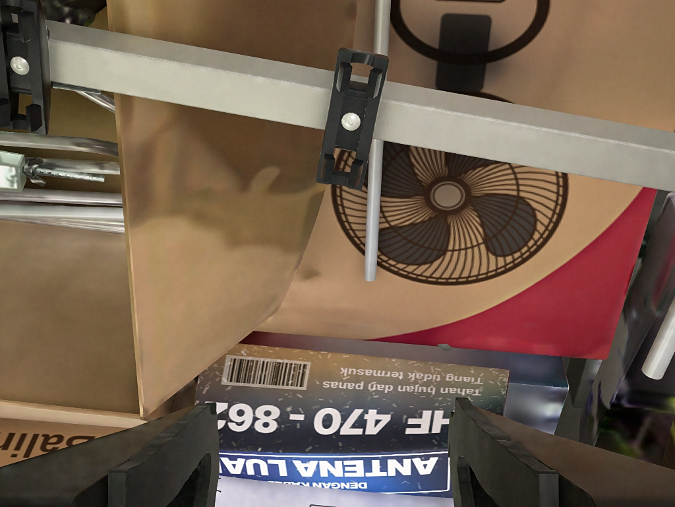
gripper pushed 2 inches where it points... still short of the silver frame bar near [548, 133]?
Yes
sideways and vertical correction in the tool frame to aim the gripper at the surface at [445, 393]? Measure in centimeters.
Move the gripper 6.2 centimeters to the right and 13.3 centimeters down.
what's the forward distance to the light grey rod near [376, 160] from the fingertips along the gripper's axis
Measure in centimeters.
27.1 centimeters from the fingertips.
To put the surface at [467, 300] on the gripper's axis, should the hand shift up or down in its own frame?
Move the gripper down.
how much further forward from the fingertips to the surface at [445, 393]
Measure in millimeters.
251 millimeters ahead.
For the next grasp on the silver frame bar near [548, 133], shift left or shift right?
Going by the photo, right.
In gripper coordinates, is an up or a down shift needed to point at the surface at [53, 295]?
The gripper should go down.
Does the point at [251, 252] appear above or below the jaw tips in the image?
In the image, the point at [251, 252] is above the jaw tips.
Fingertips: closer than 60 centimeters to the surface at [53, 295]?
Yes
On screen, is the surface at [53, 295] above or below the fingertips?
In the photo, the surface at [53, 295] is above the fingertips.
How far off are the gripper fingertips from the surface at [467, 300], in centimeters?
I'd put it at 33.0 centimeters.
